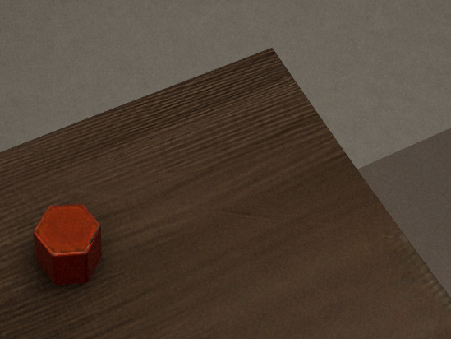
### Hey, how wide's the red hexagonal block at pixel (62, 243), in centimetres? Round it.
4

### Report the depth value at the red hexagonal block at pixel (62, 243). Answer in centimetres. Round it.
62

